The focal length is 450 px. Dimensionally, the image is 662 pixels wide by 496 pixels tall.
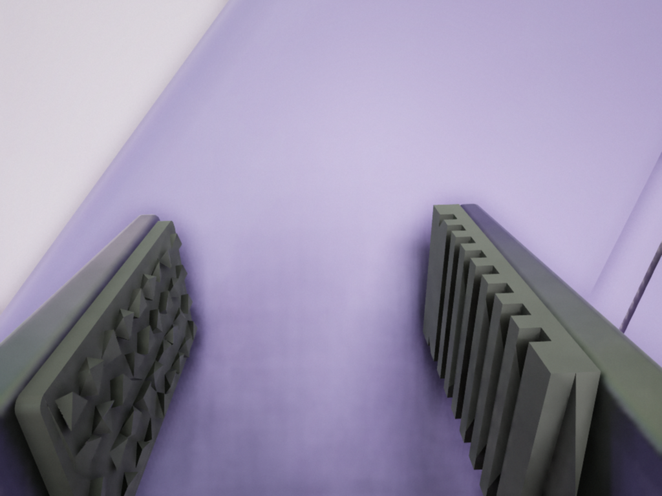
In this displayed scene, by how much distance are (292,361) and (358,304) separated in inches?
0.62

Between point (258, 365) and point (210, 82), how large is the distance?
0.186 feet

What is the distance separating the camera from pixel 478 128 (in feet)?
0.293

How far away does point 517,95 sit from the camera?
0.091 metres

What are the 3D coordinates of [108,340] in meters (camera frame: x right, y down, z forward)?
(-0.022, 0.009, 0.045)

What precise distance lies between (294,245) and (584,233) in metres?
0.055

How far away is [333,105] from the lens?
90 millimetres

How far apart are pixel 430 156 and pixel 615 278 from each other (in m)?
0.047

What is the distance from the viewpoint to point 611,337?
40 mm

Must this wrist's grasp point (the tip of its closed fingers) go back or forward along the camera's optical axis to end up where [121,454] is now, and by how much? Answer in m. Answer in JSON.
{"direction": "back", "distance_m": 0.028}

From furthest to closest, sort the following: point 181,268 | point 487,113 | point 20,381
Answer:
point 487,113
point 181,268
point 20,381

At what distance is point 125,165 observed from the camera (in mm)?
90

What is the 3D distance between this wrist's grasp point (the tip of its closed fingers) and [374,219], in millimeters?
19

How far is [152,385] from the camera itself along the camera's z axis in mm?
58

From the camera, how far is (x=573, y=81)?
9.1 cm

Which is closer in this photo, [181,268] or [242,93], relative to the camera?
[181,268]

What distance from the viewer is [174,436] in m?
0.079

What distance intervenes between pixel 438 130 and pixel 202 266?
5.3 centimetres

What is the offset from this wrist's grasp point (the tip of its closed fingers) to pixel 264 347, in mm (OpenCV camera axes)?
(-9, 13, 7)

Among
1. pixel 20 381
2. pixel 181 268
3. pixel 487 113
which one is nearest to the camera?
pixel 20 381

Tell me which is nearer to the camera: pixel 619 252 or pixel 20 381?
pixel 20 381

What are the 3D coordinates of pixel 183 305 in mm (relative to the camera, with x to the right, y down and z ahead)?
(-23, 9, 72)

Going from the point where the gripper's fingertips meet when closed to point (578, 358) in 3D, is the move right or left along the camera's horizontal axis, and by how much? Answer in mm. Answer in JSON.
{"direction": "right", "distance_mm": 23}

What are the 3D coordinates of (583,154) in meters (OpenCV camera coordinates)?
(0.050, -0.019, 0.089)

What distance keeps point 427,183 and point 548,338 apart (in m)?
0.052

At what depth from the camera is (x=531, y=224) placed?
0.283ft
